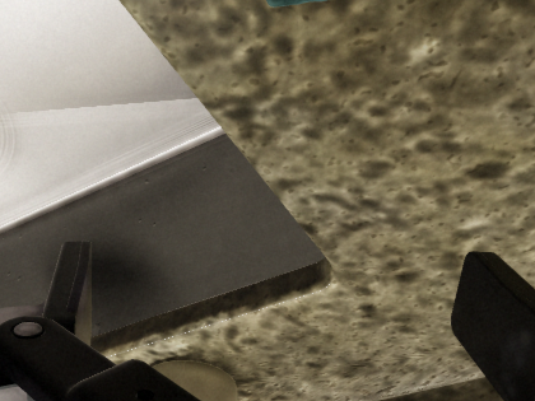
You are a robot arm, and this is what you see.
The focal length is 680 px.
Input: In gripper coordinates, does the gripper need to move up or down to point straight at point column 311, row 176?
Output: down
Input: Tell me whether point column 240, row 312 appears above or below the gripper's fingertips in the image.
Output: below
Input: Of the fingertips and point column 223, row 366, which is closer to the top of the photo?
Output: the fingertips
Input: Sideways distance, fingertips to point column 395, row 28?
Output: right: 5.5cm
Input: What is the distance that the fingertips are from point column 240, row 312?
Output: about 19.9cm
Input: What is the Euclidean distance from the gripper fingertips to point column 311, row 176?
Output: about 12.1cm
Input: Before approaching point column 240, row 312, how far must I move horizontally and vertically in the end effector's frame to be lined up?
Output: right: 1.7cm; down: 11.1cm
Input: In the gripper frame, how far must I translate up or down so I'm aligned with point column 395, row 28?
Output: up: 4.7cm
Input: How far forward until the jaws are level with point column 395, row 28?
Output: about 8.0cm
